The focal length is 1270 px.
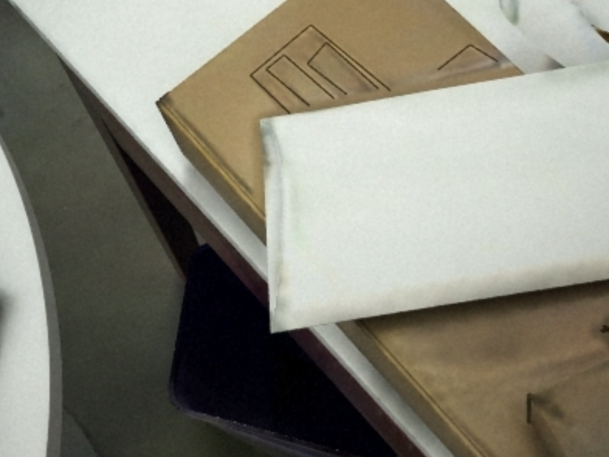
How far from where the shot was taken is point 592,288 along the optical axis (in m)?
0.717

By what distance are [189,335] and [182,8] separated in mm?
409

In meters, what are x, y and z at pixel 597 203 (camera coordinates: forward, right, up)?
(0.718, 0.166, 0.014)

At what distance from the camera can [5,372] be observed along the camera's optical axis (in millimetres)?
835

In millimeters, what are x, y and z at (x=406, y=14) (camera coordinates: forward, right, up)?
(802, 65, 136)

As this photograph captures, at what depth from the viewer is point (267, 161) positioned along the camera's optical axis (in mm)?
774

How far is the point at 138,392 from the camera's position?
1.601 m

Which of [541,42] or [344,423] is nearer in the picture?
[541,42]

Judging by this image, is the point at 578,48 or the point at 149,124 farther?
the point at 149,124

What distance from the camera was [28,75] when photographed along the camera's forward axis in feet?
5.907

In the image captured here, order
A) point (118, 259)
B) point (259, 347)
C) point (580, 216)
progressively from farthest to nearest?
point (118, 259) > point (259, 347) > point (580, 216)

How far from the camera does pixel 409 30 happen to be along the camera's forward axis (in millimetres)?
797

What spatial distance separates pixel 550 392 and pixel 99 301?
1.081 metres

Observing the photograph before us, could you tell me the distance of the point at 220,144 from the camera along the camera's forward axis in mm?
786

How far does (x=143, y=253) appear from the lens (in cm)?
167.2

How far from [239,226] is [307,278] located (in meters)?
0.139

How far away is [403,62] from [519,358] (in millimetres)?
202

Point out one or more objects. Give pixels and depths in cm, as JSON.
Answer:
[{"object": "white envelope", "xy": [361, 245], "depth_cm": 72.6}]
